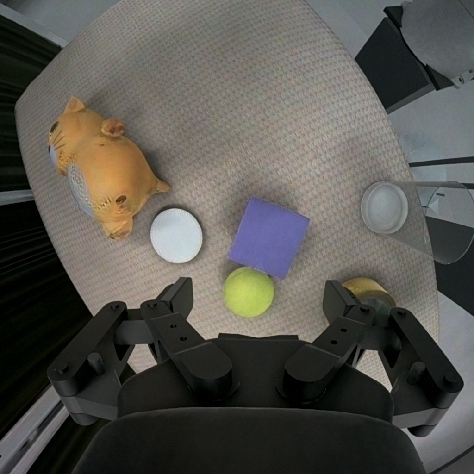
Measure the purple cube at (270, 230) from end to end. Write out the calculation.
Actual span ≈ 7.4 cm
Edges: (255, 269), (281, 206)
Span in the image = √((281 - 255)² + (269 - 206)²) = 68 px
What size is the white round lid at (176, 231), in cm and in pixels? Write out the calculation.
Actual span ≈ 7.7 cm
Edges: (176, 208), (176, 262)
Span in the image = 262 - 208 = 54 px
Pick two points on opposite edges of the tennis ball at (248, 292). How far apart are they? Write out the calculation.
Actual span ≈ 6.4 cm
Edges: (224, 283), (271, 301)
Span in the image = √((271 - 224)² + (301 - 283)²) = 50 px
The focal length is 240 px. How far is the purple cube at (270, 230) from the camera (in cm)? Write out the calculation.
Depth = focal length × actual span / span in the image = 240 × 7.4 / 68 = 26.1 cm
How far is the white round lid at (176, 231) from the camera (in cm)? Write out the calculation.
Depth = focal length × actual span / span in the image = 240 × 7.7 / 54 = 34.2 cm
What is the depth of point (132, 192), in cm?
24.3
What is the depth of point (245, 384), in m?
0.060
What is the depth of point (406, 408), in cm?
4.5
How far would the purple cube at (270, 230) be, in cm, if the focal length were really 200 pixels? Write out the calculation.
Depth = focal length × actual span / span in the image = 200 × 7.4 / 68 = 21.8 cm
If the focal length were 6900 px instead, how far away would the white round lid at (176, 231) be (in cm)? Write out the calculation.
Depth = focal length × actual span / span in the image = 6900 × 7.7 / 54 = 983.9 cm
